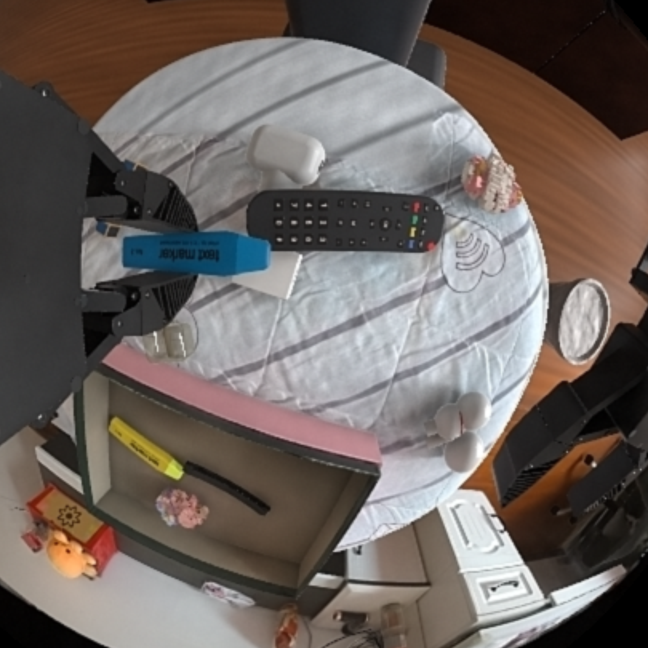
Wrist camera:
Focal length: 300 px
Question: Depth ordering question: the white figurine located at (453, 421) in front of the spot at pixel (223, 472) relative to the camera? Answer yes or no.
Answer: Yes

Question: Depth ordering question: the black strip located at (202, 476) in front of the black remote control located at (421, 218) relative to the camera? Answer yes or no.
Answer: No

Question: Depth ordering question: the blue highlighter located at (180, 256) in front of the spot at pixel (266, 218) relative to the camera? Answer yes or no.
Answer: Yes

Question: Depth ordering question: the spot at pixel (436, 204) in front of the spot at pixel (148, 512) relative to the camera? Answer yes or no.
Answer: Yes

Question: Please report the distance between the lens and the spot at pixel (240, 452).
Answer: The camera sees the spot at pixel (240, 452) at a depth of 27.8 centimetres.

